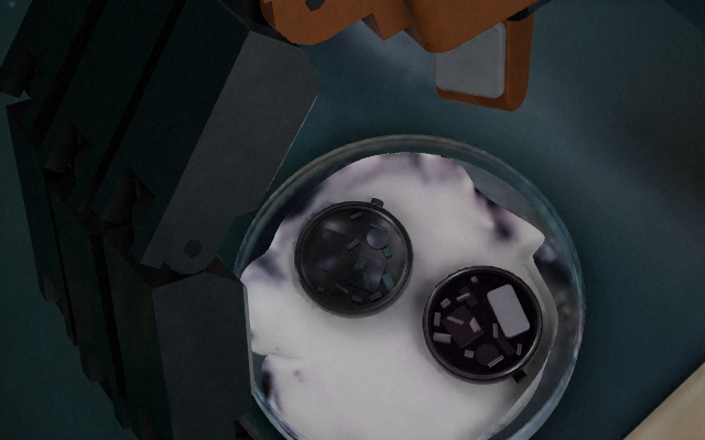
Q1. depth check: the spot at 118,311 vs the spot at 624,232, which is farther
Reply in plain English.
A1. My answer is the spot at 624,232.

Q2. How much further away from here is the spot at 545,333 than the spot at 329,11? Give it in centimetres. A rough figure will do. Reply in plain English.
A2. Close to 27 centimeters.

Q3. dist the spot at 375,207 to the spot at 118,311? Give it in centimetres. A rough figure will do. Reply in plain English.
A3. I get 24 centimeters.

Q4. Does the gap between the lens and the spot at 589,354 exceed 200 centimeters? Answer yes or no.
A4. No

